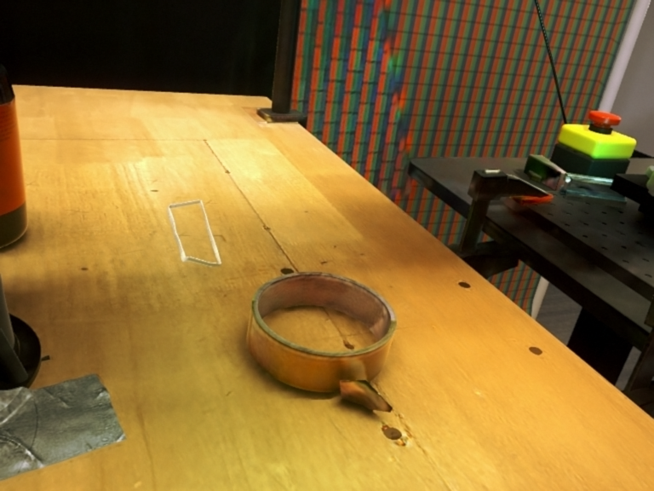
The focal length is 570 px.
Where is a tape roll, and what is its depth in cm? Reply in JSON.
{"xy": [317, 364], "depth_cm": 28.9}
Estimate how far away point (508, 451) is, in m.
0.280
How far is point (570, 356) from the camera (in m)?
0.361
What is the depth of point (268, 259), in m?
0.420
